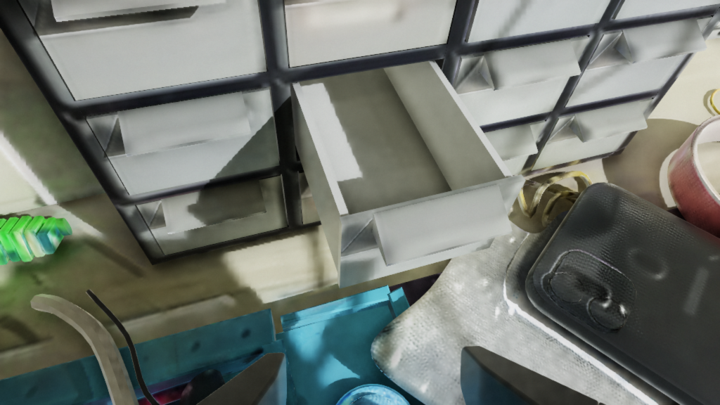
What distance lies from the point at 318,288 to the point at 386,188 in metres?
0.05

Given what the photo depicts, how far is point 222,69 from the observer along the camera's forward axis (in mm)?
114

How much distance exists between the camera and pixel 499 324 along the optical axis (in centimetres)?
14.7

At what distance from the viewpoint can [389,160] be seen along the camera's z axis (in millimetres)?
148

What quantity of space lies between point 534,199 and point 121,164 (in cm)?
15.5

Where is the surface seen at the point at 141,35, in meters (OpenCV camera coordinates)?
(-0.049, -0.037, 0.101)

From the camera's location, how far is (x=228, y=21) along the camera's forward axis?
0.342ft

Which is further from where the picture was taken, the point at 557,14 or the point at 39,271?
the point at 39,271

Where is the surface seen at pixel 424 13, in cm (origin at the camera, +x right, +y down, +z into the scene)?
(1.7, -5.0, 12.0)

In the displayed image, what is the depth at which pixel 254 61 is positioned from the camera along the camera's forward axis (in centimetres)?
11.5

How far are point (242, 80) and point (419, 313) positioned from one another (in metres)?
0.09

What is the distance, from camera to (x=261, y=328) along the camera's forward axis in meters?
0.14

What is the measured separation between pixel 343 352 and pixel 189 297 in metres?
0.06

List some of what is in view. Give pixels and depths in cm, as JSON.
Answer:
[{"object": "green toothbrush", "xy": [18, 231], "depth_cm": 15.6}, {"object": "tangled rubber bands", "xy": [565, 194], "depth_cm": 19.0}]

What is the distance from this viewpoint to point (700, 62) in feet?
0.88

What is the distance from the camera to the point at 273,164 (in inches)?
5.74

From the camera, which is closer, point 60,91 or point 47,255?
point 60,91

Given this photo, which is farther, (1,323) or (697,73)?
(697,73)
